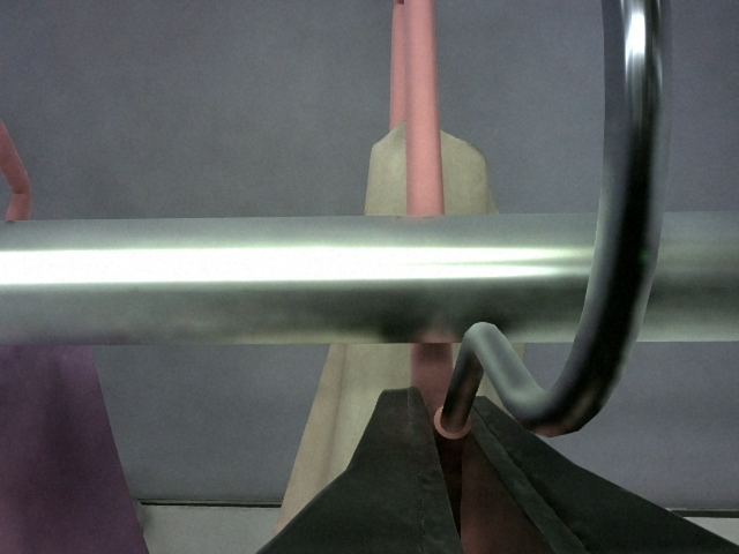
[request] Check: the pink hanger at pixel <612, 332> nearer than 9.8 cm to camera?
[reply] Yes.
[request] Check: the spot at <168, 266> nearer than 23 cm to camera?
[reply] Yes.
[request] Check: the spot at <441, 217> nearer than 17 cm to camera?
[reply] Yes.
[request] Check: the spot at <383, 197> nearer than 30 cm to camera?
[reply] Yes.
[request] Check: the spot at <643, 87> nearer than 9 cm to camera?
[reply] Yes.
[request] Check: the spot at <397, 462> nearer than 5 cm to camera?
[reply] No.
